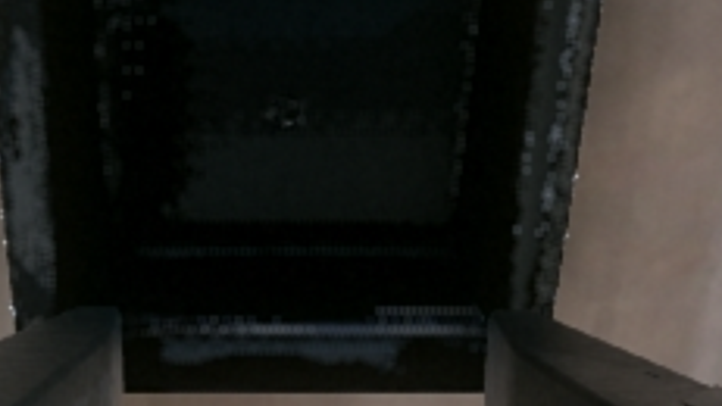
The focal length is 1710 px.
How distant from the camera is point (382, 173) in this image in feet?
0.666

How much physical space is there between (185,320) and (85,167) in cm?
2.3

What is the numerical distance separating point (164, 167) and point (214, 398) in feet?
0.138

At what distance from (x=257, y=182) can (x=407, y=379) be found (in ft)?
0.097

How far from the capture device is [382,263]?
210 mm

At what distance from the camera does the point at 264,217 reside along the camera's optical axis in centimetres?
20.6

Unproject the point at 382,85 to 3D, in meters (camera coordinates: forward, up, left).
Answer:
(0.195, 0.013, -0.002)

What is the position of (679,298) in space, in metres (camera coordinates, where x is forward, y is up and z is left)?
(0.222, -0.012, -0.040)

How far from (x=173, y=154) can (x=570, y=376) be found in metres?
0.076

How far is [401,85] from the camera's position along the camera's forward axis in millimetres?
195

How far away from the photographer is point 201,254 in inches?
8.22

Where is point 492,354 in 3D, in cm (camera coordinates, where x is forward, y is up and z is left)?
(16.4, -1.4, -1.2)

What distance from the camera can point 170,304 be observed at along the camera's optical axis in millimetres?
205

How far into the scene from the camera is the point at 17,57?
6.84 inches

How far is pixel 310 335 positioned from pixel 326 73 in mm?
33

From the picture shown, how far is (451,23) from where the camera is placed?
0.623ft

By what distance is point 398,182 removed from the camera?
20.4cm
